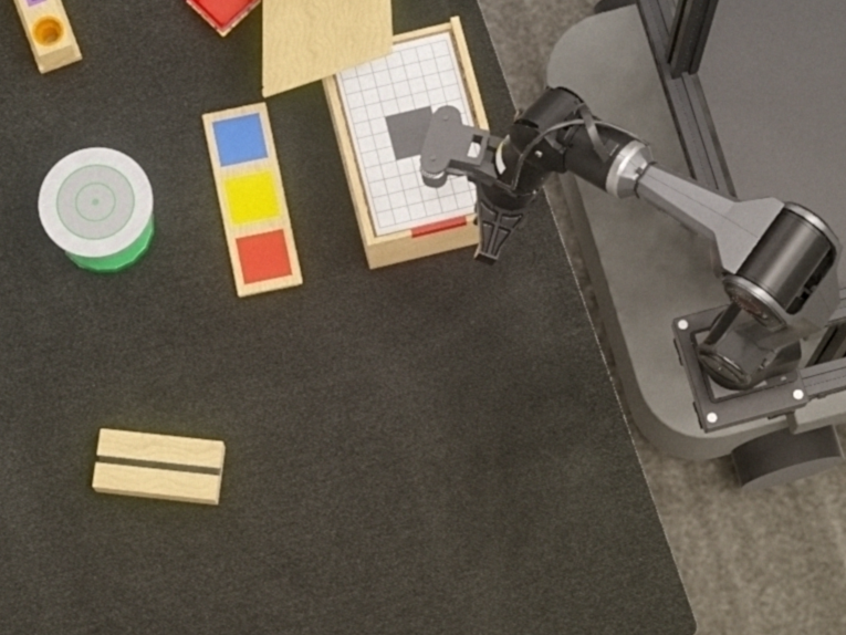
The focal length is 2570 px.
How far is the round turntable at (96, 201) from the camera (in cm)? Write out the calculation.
Real size ≈ 14.0 cm
Edge pixels: (96, 148), (96, 272)
Apparent size = 272 - 148 = 124 px
Depth = focal length · real size / apparent size = 2570 · 14.0 / 124 = 290.2 cm
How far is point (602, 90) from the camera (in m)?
3.414
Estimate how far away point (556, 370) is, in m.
2.746
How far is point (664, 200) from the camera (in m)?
2.319
